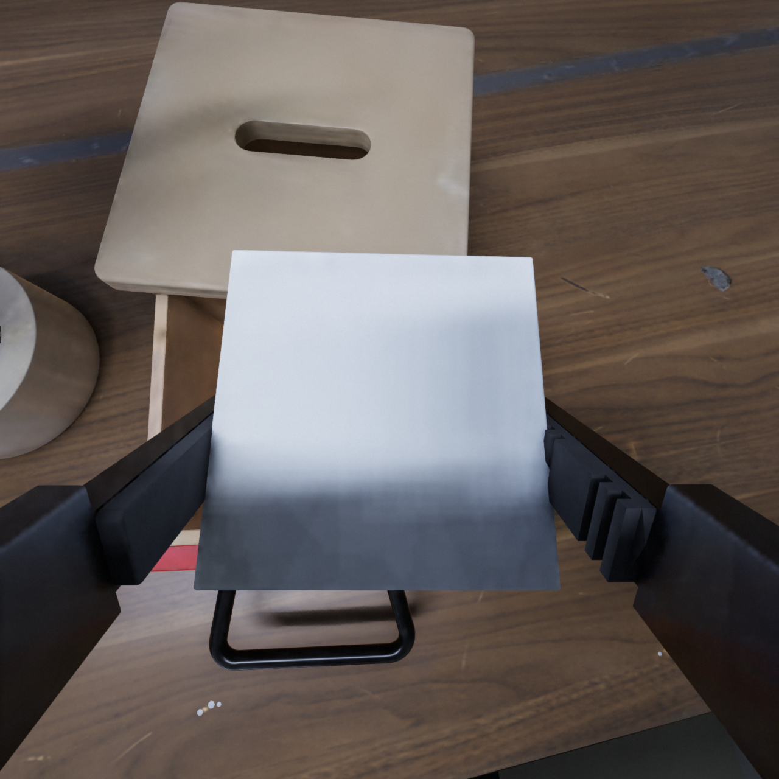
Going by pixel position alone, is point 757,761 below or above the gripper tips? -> below
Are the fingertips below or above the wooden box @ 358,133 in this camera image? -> below
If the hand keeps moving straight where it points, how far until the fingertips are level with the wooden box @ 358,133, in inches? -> 4
